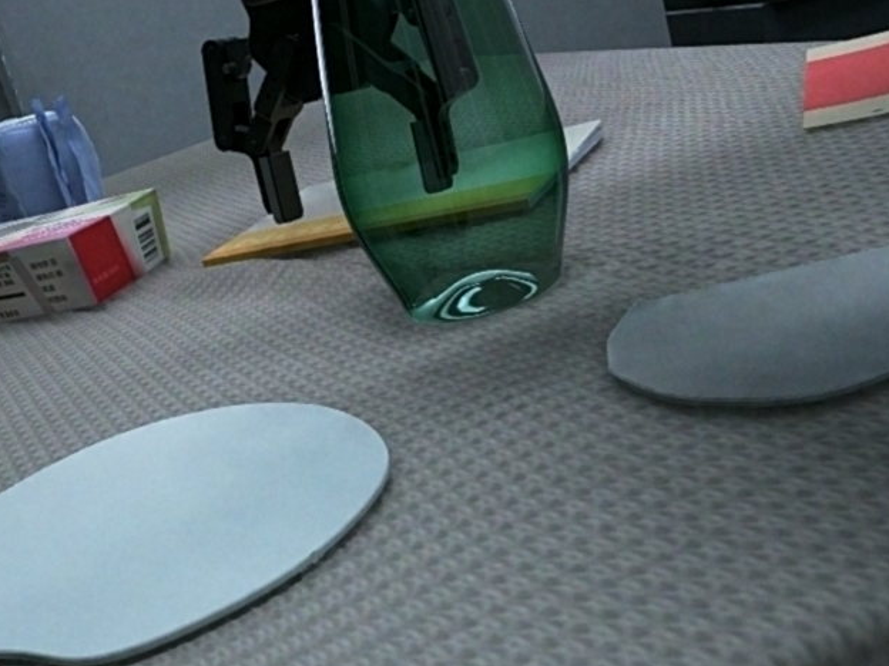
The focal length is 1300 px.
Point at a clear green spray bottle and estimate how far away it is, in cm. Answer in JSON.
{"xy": [428, 209], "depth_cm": 51.4}
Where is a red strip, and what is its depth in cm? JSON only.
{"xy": [854, 73], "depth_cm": 72.8}
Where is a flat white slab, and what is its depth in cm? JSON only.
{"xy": [221, 483], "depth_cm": 44.9}
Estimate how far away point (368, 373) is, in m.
0.52
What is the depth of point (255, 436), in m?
0.48
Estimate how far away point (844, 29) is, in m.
1.10
